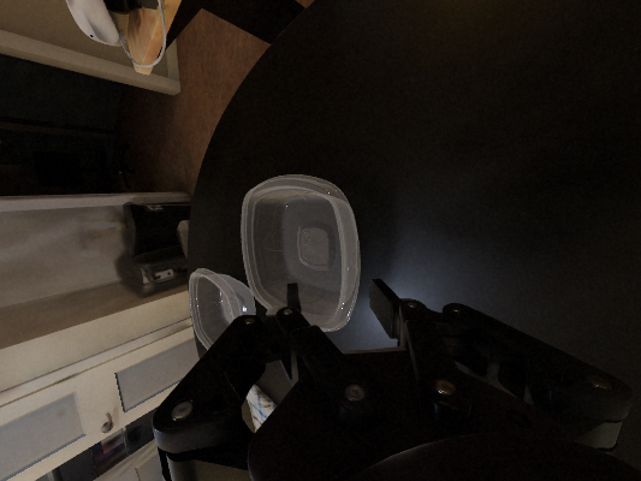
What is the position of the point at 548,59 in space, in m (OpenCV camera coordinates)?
(0.149, -0.120, 0.178)

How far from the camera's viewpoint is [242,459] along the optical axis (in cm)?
6.3

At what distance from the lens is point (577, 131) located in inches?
6.95

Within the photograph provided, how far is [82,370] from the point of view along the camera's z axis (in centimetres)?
131.7

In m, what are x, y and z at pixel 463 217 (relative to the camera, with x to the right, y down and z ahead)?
(0.120, -0.020, 0.223)

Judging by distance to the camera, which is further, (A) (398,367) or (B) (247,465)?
(A) (398,367)

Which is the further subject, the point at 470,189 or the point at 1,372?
the point at 1,372

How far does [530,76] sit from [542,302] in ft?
0.532

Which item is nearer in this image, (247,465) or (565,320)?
(247,465)

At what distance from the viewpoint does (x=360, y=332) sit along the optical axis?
12.18 inches

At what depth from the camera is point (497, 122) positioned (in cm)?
19.9

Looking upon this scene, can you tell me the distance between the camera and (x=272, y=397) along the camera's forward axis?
0.460m

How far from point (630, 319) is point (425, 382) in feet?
0.652

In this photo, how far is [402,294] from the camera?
0.268 meters

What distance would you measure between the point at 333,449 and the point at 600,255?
0.722ft

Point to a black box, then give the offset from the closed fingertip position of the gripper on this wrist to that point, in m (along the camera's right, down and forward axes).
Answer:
(159,225), offset (-1.228, -0.151, 1.549)

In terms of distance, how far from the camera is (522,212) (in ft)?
0.656

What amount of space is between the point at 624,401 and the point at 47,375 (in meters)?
2.005
